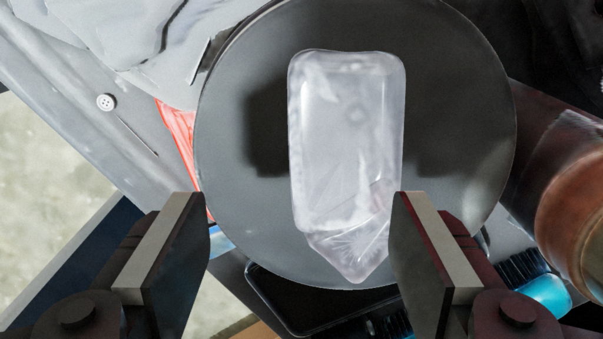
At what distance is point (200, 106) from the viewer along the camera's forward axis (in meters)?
0.127

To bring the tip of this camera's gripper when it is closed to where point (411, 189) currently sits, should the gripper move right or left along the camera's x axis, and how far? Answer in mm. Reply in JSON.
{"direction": "right", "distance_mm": 41}

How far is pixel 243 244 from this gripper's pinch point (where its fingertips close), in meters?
0.057

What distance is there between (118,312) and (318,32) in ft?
0.303

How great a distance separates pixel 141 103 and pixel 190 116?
0.130ft

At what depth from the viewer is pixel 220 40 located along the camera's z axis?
0.184 m

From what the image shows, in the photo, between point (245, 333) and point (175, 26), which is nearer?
point (175, 26)

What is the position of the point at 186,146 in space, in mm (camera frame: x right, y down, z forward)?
(-75, -15, 247)

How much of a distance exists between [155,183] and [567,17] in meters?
0.263

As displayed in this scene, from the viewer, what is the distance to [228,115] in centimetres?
12.8

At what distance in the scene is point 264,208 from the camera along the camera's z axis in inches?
5.64

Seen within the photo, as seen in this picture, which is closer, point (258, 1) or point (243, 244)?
point (243, 244)

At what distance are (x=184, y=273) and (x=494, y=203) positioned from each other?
114mm

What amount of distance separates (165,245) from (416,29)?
93mm

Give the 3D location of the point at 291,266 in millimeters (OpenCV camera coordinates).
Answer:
(-4, 40, 155)

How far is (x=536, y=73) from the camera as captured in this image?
0.753 feet

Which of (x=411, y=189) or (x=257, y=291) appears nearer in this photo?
(x=411, y=189)

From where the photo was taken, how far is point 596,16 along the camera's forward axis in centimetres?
16.4

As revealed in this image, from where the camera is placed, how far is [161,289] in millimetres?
71

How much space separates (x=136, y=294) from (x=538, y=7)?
0.640 feet

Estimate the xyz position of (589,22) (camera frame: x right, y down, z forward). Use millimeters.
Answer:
(125, -64, 165)

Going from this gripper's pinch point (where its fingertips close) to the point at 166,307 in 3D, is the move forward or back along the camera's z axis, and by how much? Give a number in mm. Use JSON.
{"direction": "back", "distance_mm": 26}

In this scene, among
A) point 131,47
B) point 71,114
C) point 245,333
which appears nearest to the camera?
point 131,47

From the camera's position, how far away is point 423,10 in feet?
0.372

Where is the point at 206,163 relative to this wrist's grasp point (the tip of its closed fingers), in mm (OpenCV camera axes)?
(-33, -18, 36)

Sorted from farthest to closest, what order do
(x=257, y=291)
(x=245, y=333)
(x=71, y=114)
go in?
(x=245, y=333) > (x=257, y=291) > (x=71, y=114)

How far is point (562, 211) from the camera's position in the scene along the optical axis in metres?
0.125
